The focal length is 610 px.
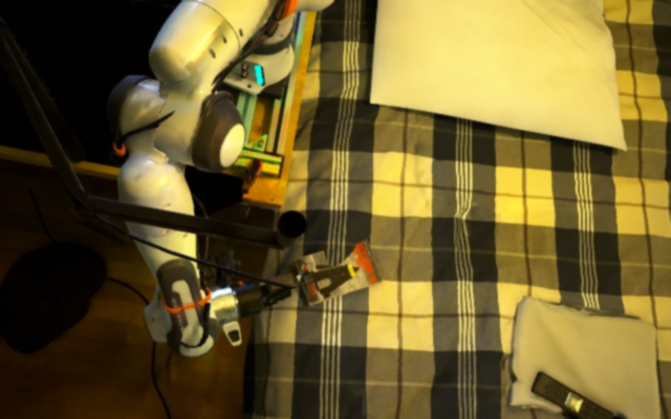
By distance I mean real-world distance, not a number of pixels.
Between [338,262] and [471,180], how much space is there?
15.74 inches

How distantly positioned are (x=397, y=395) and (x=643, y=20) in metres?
1.236

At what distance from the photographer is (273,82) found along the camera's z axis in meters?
1.305

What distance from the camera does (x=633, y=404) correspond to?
4.441 feet

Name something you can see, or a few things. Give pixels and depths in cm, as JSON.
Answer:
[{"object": "black remote", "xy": [586, 408], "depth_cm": 136.3}, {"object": "folded cloth", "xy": [615, 345], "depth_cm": 140.0}]

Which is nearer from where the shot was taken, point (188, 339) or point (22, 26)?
point (188, 339)

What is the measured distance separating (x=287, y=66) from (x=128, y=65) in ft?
1.144

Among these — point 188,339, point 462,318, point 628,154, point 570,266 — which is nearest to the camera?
point 188,339

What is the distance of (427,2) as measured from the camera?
1.477 meters

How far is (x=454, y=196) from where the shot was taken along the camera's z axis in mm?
1470

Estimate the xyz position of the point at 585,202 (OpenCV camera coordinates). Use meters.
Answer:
(0.623, -0.017, 1.527)

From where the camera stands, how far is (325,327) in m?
1.317

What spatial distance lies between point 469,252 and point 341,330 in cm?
36.4

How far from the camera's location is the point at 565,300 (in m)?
1.438

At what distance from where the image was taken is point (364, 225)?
1393mm

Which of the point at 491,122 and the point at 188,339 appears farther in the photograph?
the point at 491,122

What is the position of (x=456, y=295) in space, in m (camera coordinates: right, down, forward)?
(0.276, 0.197, 1.395)

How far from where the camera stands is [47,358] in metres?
1.809
